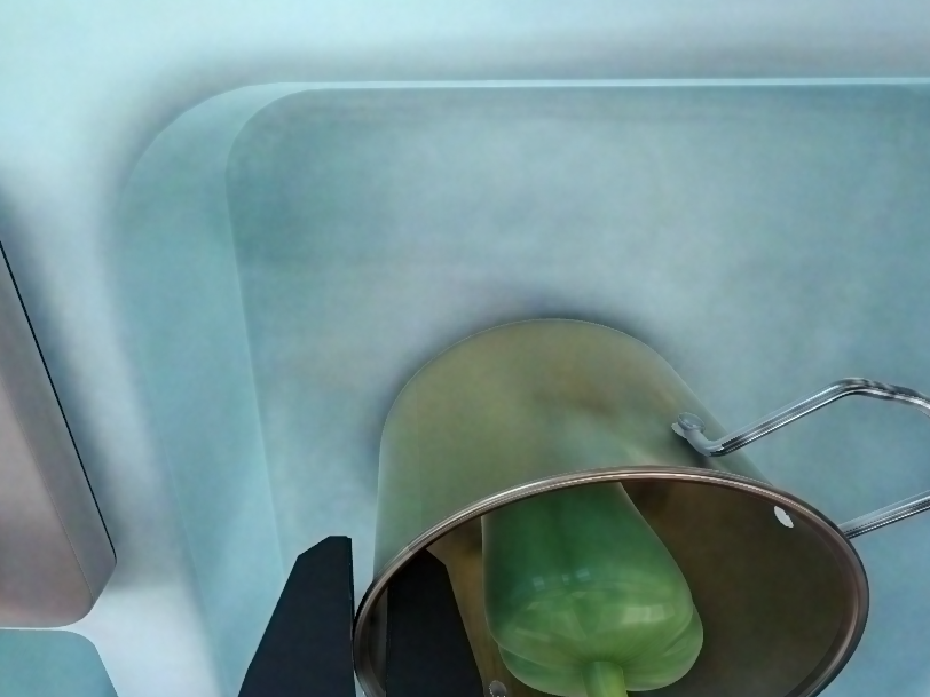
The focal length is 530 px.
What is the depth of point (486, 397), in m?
0.115
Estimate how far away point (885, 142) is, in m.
0.121
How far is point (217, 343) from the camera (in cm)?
11.9
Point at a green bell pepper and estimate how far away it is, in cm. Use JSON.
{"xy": [594, 553], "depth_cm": 11.0}
